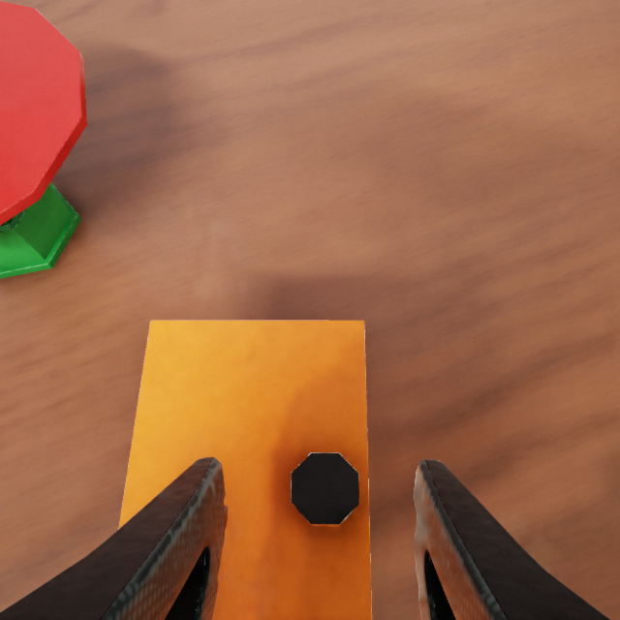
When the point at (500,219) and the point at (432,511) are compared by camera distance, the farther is the point at (500,219).
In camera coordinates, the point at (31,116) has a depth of 16.0 cm.
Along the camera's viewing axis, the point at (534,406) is 18.5 cm out.
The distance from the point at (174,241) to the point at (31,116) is 7.2 cm.
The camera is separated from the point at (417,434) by 18.3 cm.
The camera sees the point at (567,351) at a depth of 19.3 cm.
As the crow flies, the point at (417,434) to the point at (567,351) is 6.5 cm.
